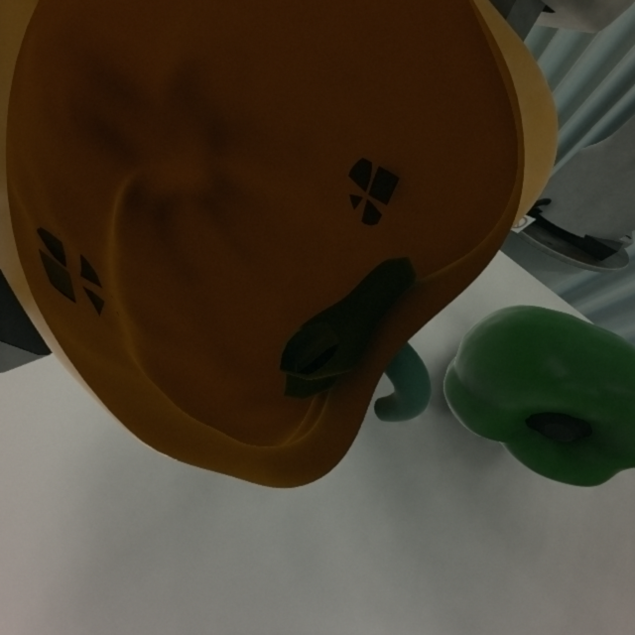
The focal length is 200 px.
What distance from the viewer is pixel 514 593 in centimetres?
10.8

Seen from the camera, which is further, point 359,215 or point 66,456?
point 66,456

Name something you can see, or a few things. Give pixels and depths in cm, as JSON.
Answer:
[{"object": "green pepper", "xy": [571, 425], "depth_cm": 9.2}]

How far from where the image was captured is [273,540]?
0.106 meters

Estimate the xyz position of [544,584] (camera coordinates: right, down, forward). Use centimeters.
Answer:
(12.8, 15.1, 11.1)

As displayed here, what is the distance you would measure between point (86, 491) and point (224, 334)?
131 millimetres

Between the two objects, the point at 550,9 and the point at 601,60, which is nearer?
the point at 550,9

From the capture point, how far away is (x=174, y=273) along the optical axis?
77 millimetres

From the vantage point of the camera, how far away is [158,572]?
0.095m

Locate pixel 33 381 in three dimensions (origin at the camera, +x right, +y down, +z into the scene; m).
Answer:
(-0.185, 0.042, 0.129)

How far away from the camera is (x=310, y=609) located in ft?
0.313

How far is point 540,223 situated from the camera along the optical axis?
0.368 m

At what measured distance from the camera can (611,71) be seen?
2.617 ft

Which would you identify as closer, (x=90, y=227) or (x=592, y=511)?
(x=90, y=227)

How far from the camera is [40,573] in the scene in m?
0.090

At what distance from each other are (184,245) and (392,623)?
0.202 m

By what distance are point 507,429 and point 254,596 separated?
15.3 centimetres

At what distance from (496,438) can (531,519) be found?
76 millimetres
